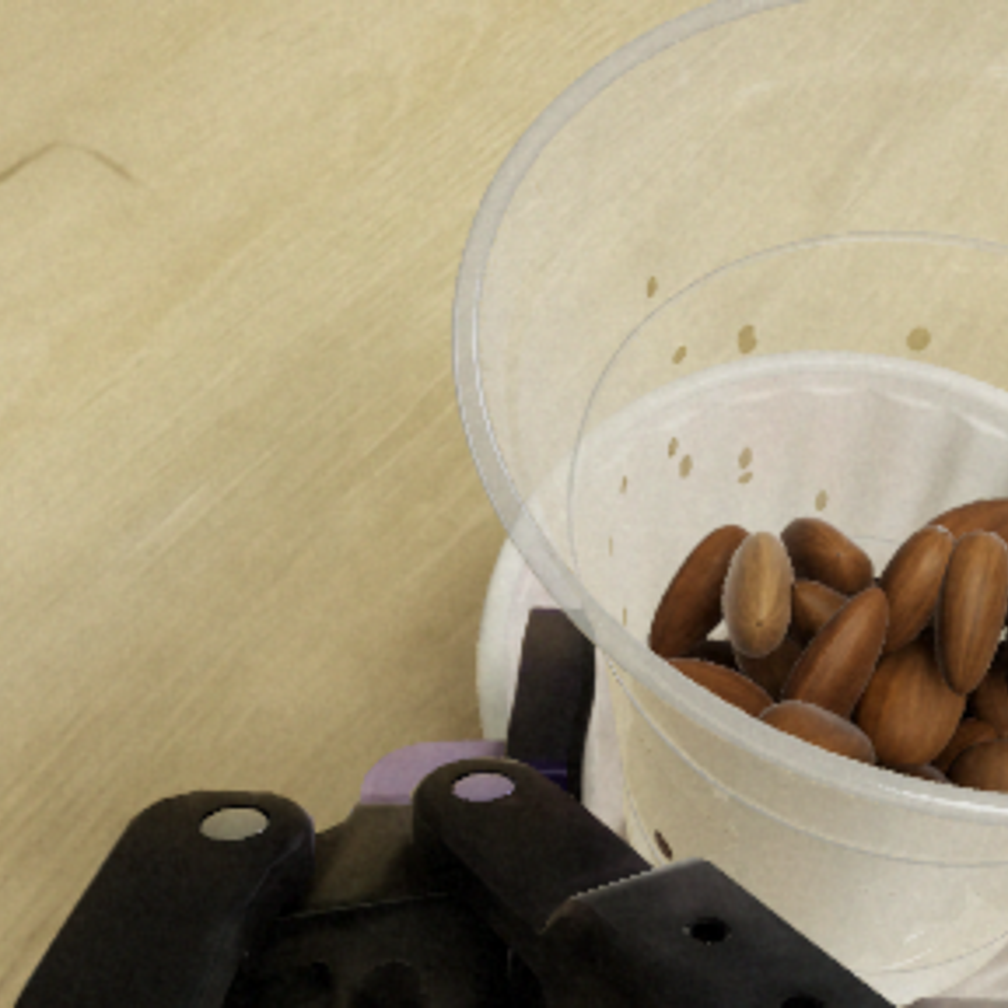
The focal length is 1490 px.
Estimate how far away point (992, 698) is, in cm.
20.4
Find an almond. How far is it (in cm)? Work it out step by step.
Pixel: (936, 575)
Edge pixels: (854, 598), (982, 675)
Apparent size = √((982 − 854)² + (675 − 598)²) = 149 px
Real size ≈ 1.9 cm
Distance = focal length × real size ÷ apparent size = 1490 × 1.9 ÷ 149 = 19.0 cm
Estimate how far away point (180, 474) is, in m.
0.33
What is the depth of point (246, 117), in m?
0.39
